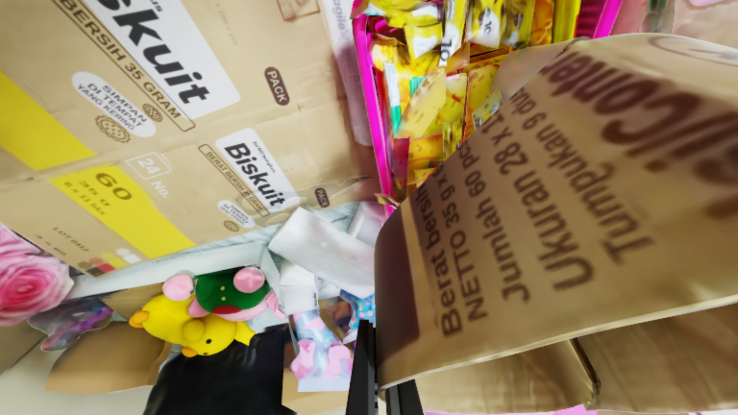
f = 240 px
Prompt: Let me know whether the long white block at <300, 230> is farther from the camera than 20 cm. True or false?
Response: true

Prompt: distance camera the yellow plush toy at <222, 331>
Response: 37.1 cm

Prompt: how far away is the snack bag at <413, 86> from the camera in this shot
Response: 19.8 cm

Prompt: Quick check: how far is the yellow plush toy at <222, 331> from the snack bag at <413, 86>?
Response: 43.6 cm

